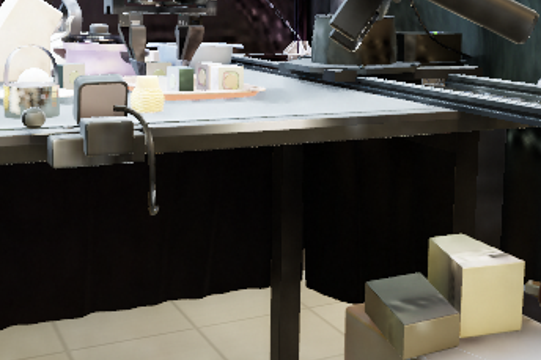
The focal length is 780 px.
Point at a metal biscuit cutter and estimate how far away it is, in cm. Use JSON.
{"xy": [16, 104], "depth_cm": 78.5}
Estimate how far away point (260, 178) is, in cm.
170.3
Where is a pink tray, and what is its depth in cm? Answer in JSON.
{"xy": [249, 91], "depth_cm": 99.7}
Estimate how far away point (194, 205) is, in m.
1.637
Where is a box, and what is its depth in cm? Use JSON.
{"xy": [431, 332], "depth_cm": 84.5}
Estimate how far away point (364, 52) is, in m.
1.164
